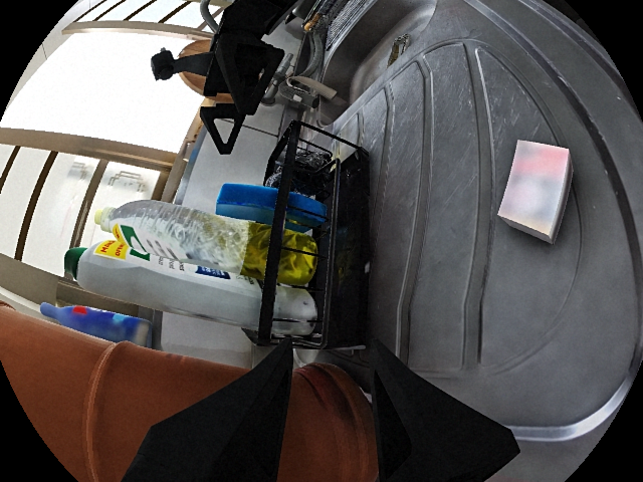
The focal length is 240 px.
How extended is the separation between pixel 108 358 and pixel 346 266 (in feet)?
0.825

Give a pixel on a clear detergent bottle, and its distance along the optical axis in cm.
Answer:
(243, 250), 19.9 cm

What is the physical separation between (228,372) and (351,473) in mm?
142

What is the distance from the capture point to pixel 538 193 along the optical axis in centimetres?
8.0

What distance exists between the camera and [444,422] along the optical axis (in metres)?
0.038

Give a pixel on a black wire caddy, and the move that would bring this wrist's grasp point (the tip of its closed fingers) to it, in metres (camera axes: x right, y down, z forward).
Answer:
[340,227], offset (0.018, -0.067, 0.191)

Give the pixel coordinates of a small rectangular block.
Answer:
(537, 194)

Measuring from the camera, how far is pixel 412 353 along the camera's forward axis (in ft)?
0.529

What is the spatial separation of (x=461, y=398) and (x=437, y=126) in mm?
218

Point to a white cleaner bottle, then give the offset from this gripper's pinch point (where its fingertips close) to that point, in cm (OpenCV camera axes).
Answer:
(223,288), offset (-8.6, -1.1, 8.0)

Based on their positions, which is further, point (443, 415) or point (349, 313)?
point (349, 313)

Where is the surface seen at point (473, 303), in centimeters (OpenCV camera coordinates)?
(10.0, 4.1, 12.9)

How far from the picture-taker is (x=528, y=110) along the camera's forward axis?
9.9 cm

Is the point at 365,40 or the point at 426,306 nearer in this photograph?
the point at 426,306

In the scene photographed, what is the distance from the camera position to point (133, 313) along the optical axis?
346 millimetres

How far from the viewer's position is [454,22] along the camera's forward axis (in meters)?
0.151

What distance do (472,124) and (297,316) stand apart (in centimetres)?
22.2

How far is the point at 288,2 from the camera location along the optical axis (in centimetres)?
21.7

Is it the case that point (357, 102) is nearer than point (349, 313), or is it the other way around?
point (349, 313)

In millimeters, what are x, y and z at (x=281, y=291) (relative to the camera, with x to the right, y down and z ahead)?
(-37, 47, 214)

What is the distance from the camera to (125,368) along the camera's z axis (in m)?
0.114
